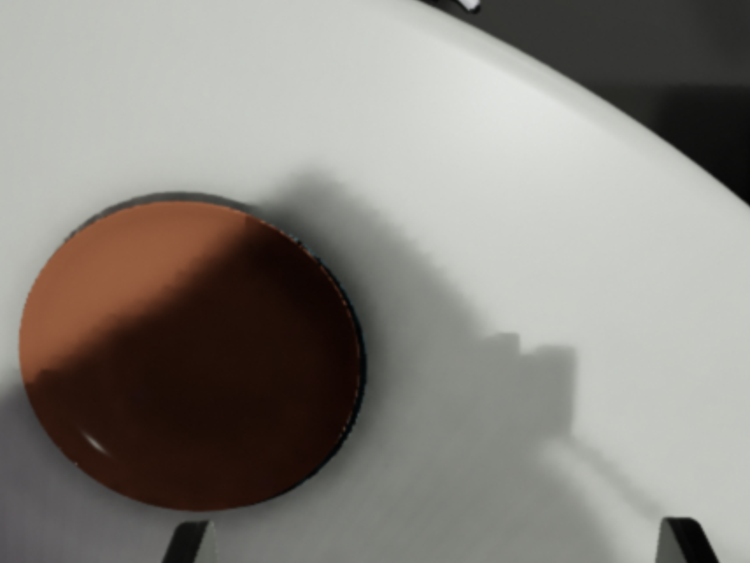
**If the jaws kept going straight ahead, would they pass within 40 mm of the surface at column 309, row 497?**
No.

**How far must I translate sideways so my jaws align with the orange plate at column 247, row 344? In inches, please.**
Roughly 2.1 in left for the orange plate at column 247, row 344.

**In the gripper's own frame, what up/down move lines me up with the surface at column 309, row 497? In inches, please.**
The TCP, moving up or down in the gripper's own frame to center on the surface at column 309, row 497, needs to go 2.3 in down.

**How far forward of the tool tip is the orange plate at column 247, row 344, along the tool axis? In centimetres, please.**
I'd say 7.1 cm.

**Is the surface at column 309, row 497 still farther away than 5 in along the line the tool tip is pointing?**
No.

